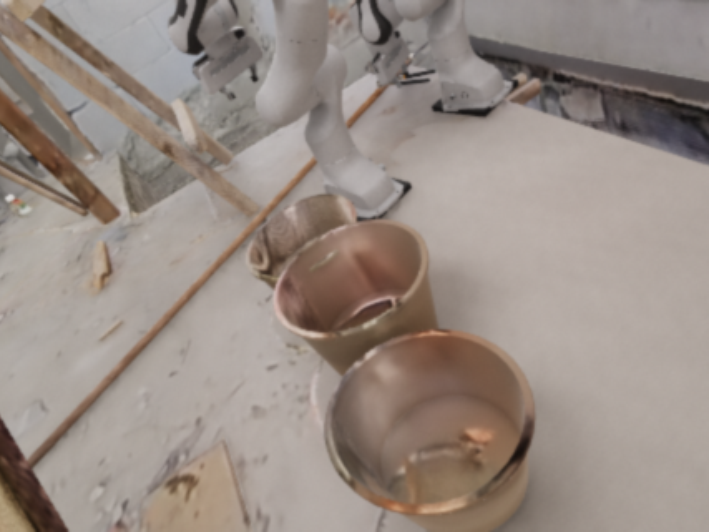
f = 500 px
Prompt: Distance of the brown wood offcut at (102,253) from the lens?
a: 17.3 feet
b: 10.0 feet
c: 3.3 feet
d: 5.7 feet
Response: d

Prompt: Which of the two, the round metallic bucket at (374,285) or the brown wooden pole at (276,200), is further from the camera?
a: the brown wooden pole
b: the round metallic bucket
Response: a

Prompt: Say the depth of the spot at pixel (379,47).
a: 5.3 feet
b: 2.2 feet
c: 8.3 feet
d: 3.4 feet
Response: a

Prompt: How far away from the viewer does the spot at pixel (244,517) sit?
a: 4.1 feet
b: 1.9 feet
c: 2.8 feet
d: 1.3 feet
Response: c

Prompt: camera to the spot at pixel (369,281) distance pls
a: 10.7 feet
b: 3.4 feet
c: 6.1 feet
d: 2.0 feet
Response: b

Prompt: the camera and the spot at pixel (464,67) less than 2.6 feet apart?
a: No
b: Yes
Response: a

